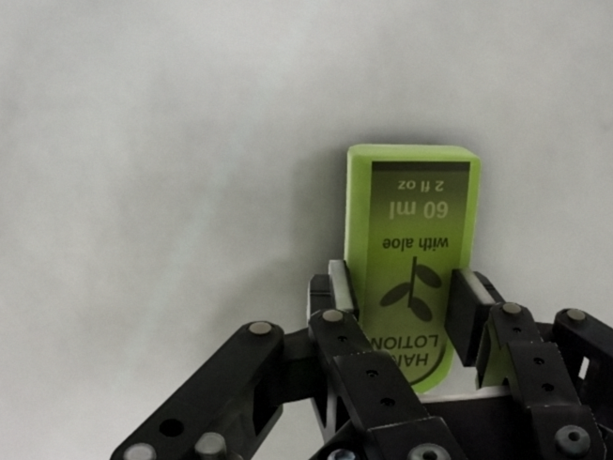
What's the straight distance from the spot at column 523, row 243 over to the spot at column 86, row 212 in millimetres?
173
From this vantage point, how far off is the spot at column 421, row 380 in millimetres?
165
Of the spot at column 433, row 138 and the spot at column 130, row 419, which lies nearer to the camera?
spot at column 433, row 138
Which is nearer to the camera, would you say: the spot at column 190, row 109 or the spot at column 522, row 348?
spot at column 522, row 348
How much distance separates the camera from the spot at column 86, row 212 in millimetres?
172
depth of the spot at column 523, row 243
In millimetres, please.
182
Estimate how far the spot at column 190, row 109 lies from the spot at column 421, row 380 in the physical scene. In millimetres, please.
126
